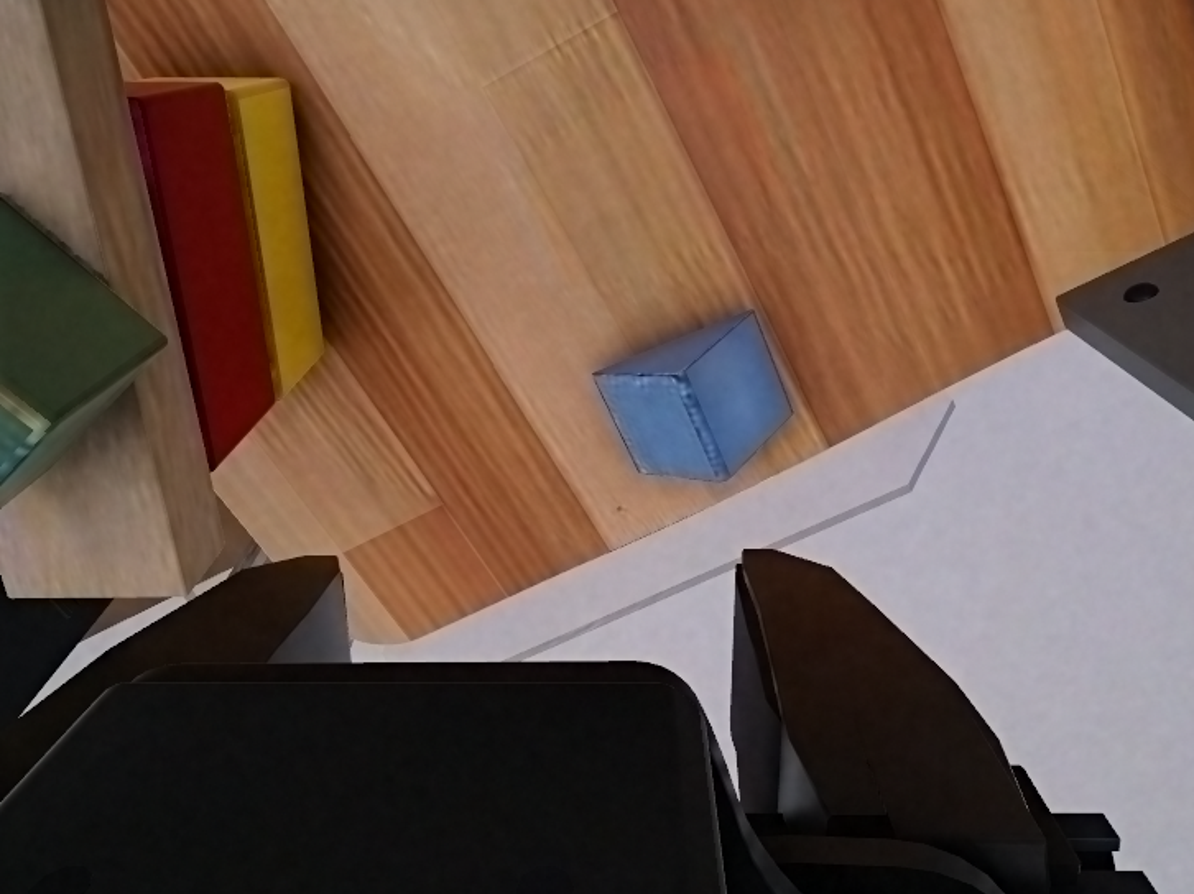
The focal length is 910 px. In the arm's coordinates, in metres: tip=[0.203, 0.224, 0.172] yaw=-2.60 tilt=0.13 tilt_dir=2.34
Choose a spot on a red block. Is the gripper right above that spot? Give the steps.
Red block: pixel (201, 209)
Spot straight below the gripper: (571, 336)
Error right in the picture ≈ -0.057 m
Error up in the picture ≈ 0.041 m
Picture right, in the arm's axes = (cos(yaw), sin(yaw)) = (cos(-2.60), sin(-2.60)) = (-0.857, -0.516)
Picture up, in the arm's axes = (-sin(yaw), cos(yaw)) = (0.516, -0.857)
Move = error right × picture right + error up × picture up = -0.057 × (-0.857, -0.516) + 0.041 × (0.516, -0.857) = (0.070, -0.006) m
New position = tip + move = (0.203, 0.224) + (0.070, -0.006) = (0.273, 0.218) m
Length of the move = √(0.070² + (-0.006)²) = 0.070 m
Lined up (within 0.02 m)? 0.070 ≥ 0.02, so no
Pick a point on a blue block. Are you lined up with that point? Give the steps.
Blue block: pixel (708, 391)
Spot straight below the gripper: (571, 336)
Error right in the picture ≈ 0.030 m
Error up in the picture ≈ -0.006 m
Picture right, in the arm's axes = (cos(yaw), sin(yaw)) = (cos(-2.60), sin(-2.60)) = (-0.857, -0.516)
Picture up, in the arm's axes = (-sin(yaw), cos(yaw)) = (0.516, -0.857)
Move = error right × picture right + error up × picture up = 0.030 × (-0.857, -0.516) + (-0.006) × (0.516, -0.857) = (-0.029, -0.010) m
New position = tip + move = (0.203, 0.224) + (-0.029, -0.010) = (0.174, 0.214) m
Length of the move = √((-0.029)² + (-0.010)²) = 0.031 m
Lined up (within 0.02 m)? 0.031 ≥ 0.02, so no
